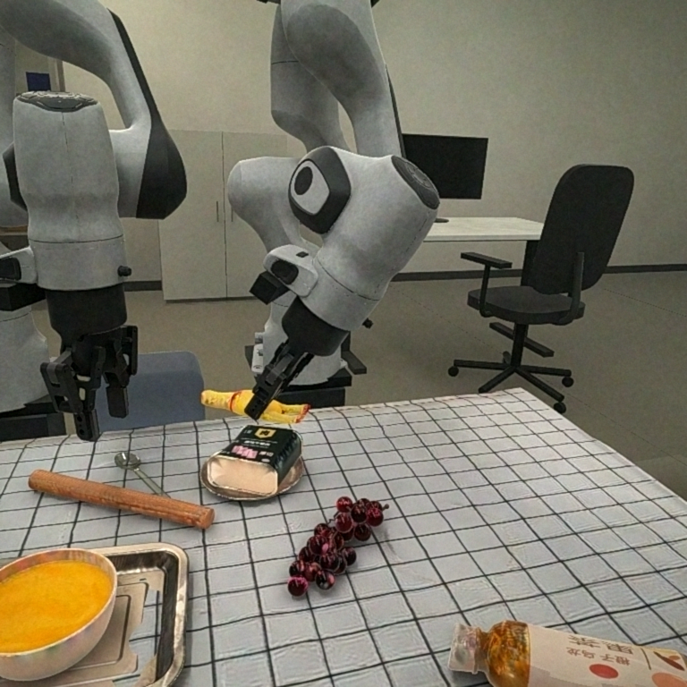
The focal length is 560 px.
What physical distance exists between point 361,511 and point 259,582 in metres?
0.128

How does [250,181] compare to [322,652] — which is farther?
[250,181]

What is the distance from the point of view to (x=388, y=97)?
71.3 centimetres

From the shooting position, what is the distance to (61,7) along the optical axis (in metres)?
0.622

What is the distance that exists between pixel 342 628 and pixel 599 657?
0.220 metres

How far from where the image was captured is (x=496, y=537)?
65.7 cm

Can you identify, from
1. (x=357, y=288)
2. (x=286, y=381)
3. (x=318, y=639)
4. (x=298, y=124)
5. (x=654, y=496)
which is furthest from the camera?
(x=298, y=124)

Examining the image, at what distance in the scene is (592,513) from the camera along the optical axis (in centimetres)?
70.8

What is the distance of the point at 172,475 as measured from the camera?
0.749m

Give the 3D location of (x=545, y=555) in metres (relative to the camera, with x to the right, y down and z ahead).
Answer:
(0.227, 0.238, 0.632)

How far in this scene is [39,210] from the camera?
0.520 m

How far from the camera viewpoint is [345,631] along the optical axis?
1.706 ft

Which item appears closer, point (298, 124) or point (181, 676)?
point (181, 676)

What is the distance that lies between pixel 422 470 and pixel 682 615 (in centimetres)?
33.3

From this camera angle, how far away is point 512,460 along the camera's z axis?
2.699 ft

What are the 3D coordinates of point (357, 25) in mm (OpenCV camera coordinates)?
(16, -372, 658)

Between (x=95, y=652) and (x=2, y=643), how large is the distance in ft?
0.251
